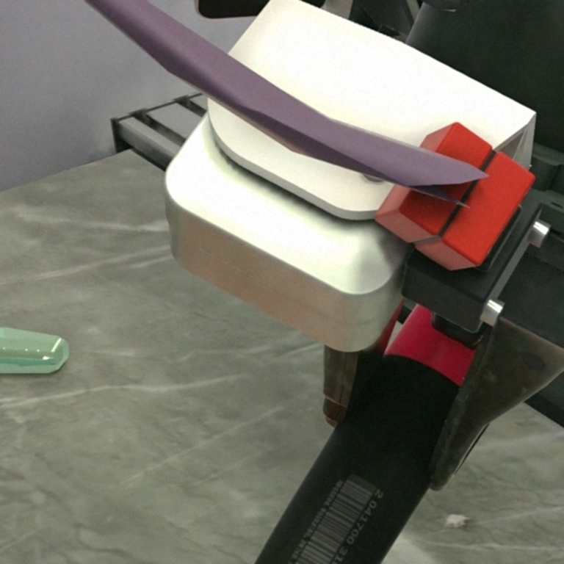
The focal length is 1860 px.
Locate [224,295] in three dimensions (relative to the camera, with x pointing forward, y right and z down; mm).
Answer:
(898, -28, 7)

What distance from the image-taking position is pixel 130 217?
991 millimetres

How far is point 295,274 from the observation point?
302 mm

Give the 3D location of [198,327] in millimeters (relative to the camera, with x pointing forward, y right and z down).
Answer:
(872, -39, 22)

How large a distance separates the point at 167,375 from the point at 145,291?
8.6cm

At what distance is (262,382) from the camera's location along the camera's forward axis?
2.692ft

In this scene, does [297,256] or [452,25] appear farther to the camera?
[452,25]

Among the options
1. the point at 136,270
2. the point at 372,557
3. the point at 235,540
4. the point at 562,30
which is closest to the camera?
the point at 562,30

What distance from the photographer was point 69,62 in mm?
1103

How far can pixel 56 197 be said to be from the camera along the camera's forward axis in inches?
40.34

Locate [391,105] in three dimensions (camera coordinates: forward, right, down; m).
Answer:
(0.310, 0.018, -0.029)

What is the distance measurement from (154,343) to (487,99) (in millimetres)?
564

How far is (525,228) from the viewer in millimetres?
305

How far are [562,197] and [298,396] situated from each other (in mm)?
455

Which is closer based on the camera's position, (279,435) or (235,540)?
(235,540)

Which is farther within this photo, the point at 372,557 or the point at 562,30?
the point at 372,557

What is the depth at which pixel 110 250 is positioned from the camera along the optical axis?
958 millimetres

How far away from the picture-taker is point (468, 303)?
0.30 meters

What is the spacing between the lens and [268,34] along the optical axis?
31.7cm

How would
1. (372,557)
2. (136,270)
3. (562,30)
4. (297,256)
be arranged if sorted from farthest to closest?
(136,270), (372,557), (562,30), (297,256)

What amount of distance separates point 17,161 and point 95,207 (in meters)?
0.12

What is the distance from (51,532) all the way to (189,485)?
0.195 feet

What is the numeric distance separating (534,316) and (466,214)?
72 mm
